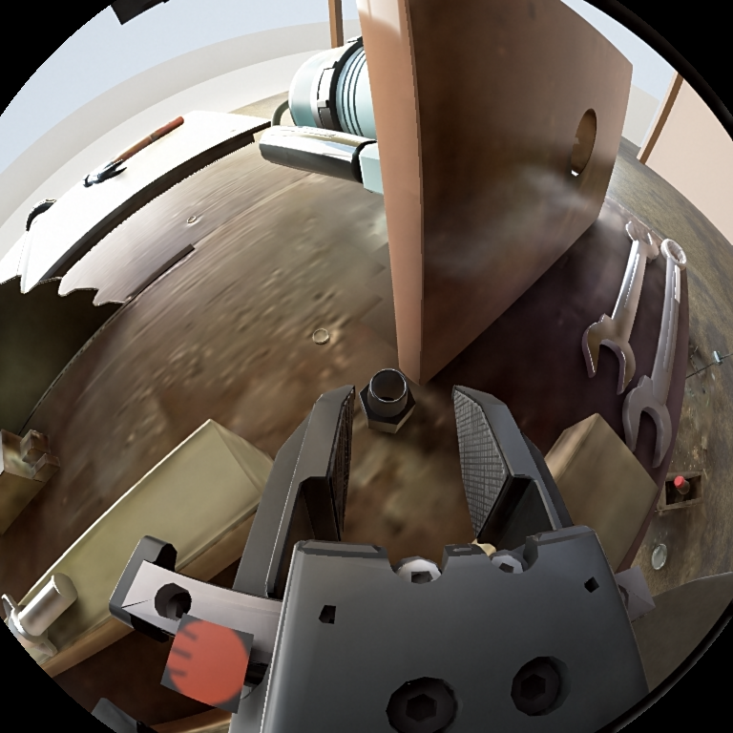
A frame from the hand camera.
3D dist the open end wrench at (612, 335) to the spot at pixel (442, 242): 155mm
3D dist the machine table at (53, 231) to the combination wrench at (659, 387): 818mm
3D dist the dark hex fitting at (403, 406) to the spot at pixel (651, 561): 1543mm
3D dist the spot at pixel (568, 438) to the spot at pixel (398, 214): 122mm
3D dist the spot at pixel (235, 219) to the spot at pixel (93, 426): 190mm
estimated depth of the combination wrench at (659, 387): 136mm
extra depth of the machine table at (53, 231) over the dark hex fitting at (403, 406): 180mm
